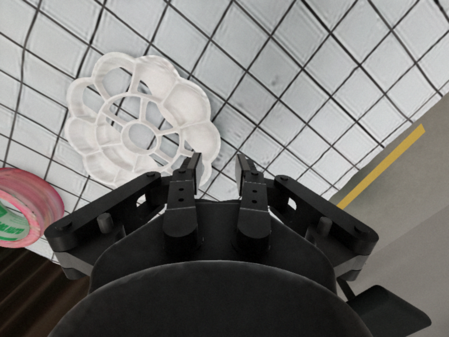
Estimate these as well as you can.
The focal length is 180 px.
Prompt: How far should the end effector advance along its axis to be level with the white flower-shaped paint palette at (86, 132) (cm)?
Response: 7.6 centimeters.

Prompt: How much approach distance remains between the fingertips and the surface at (156, 6) (cm)?
Response: 7.7 centimeters.

Prompt: Is the surface at (74, 27) less than 31 centimeters away from the gripper tips or not?
Response: Yes.

Prompt: From the end effector's own viewpoint, up or down to point at the white flower-shaped paint palette?
Response: Up.

Prompt: Based on this wrist cam shot, is the surface at (6, 87) left of where the TCP is now?
Response: Yes.

